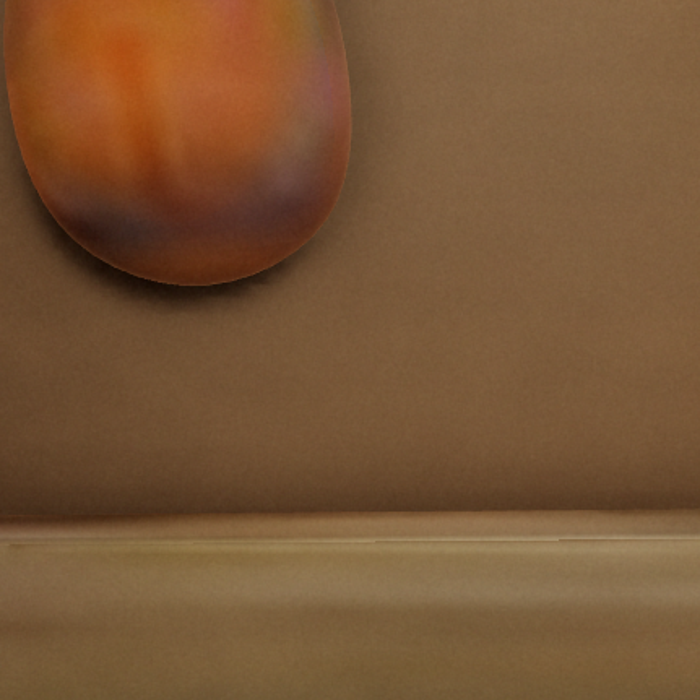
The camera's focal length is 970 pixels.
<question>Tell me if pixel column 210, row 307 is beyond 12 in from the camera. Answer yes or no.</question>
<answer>no</answer>
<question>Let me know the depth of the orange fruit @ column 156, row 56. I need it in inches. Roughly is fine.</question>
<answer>6</answer>
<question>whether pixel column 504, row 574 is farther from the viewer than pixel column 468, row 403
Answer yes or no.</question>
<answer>no</answer>
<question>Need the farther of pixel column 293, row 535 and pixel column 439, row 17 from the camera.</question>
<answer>pixel column 439, row 17</answer>
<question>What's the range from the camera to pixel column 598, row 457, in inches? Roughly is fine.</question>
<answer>8</answer>
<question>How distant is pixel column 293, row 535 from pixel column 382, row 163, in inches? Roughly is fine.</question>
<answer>5</answer>
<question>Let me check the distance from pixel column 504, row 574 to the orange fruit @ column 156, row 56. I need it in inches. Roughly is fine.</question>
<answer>4</answer>
